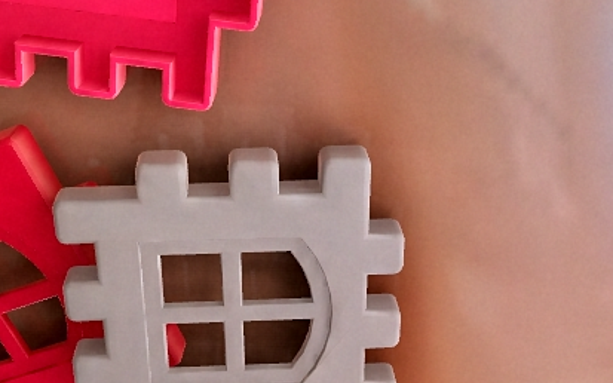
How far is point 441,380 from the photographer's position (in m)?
0.162

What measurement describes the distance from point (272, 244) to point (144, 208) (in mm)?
21

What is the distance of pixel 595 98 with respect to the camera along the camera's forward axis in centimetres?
13.6

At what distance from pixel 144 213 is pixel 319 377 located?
4.1 centimetres

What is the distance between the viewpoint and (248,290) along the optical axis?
0.509 feet

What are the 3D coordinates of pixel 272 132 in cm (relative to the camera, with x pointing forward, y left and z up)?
(14.1, 0.5, 0.9)

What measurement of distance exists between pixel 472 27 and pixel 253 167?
38 mm

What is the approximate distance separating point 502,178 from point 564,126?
0.041 feet

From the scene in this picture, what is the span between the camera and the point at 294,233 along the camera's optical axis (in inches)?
5.51

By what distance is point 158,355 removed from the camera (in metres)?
0.149

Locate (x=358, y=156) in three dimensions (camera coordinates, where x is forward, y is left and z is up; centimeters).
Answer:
(13.6, -0.8, 0.5)

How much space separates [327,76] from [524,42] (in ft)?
0.096

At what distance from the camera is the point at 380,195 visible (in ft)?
0.477

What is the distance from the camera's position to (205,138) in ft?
0.467

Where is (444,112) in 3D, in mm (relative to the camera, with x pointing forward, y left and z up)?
(138, -21, 12)

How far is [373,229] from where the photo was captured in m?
0.143

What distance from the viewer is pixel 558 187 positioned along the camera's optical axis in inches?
5.63
